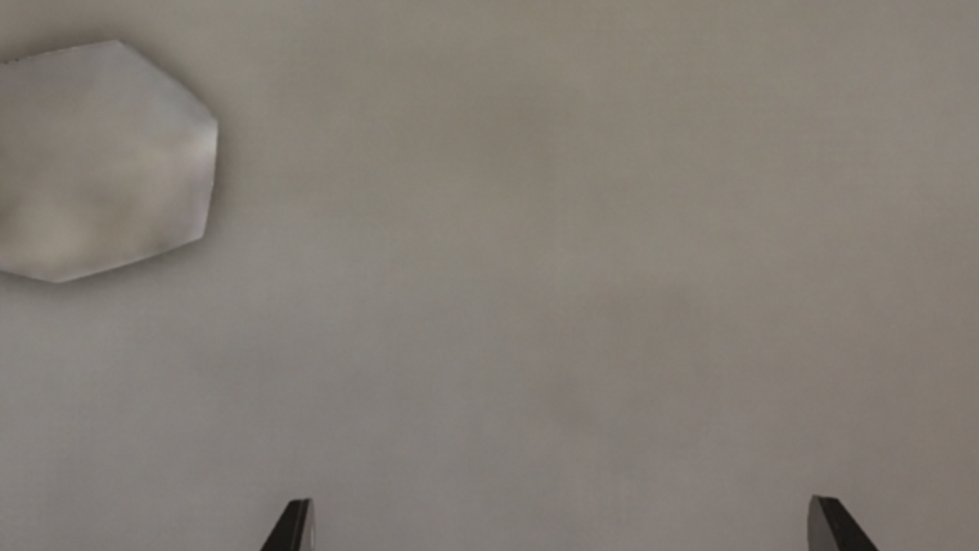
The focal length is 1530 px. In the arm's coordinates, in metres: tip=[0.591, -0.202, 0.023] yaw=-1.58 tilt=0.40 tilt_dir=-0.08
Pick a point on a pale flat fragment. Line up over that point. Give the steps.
Pale flat fragment: pixel (114, 150)
Spot straight below the gripper: (529, 374)
Offset right in the picture: about -0.052 m
Offset up in the picture: about 0.031 m
Picture right, in the arm's axes = (cos(yaw), sin(yaw)) = (cos(-1.58), sin(-1.58)) = (-0.009, -1.000)
Picture up, in the arm's axes = (-sin(yaw), cos(yaw)) = (1.000, -0.009)
Move = offset right * picture right + offset up * picture up = -0.052 * (-0.009, -1.000) + 0.031 * (1.000, -0.009) = (0.031, 0.052) m
New position = tip + move = (0.591, -0.202) + (0.031, 0.052) = (0.622, -0.150) m
Distance to move = sqrt(0.031^2 + 0.052^2) = 0.061 m
Lined up already (within 0.02 m)? 0.061 >= 0.02, so no
